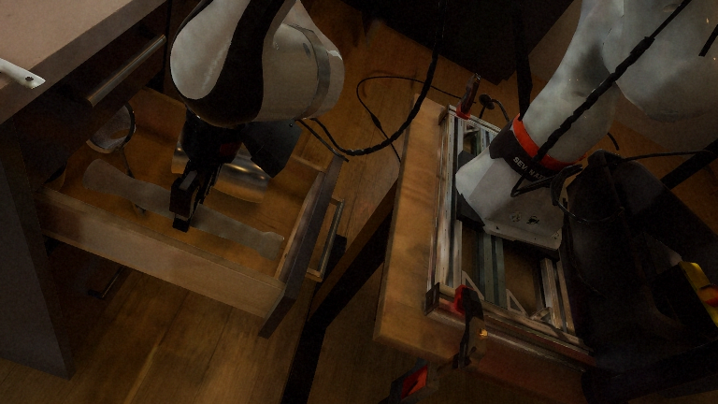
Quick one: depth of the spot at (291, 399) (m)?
1.022 meters
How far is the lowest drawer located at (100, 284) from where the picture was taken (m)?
0.915 meters
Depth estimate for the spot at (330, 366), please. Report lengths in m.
1.288 meters
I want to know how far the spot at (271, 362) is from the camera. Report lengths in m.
1.223 meters
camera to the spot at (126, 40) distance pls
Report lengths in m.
0.568 meters
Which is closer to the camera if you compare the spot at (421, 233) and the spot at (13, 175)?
the spot at (13, 175)
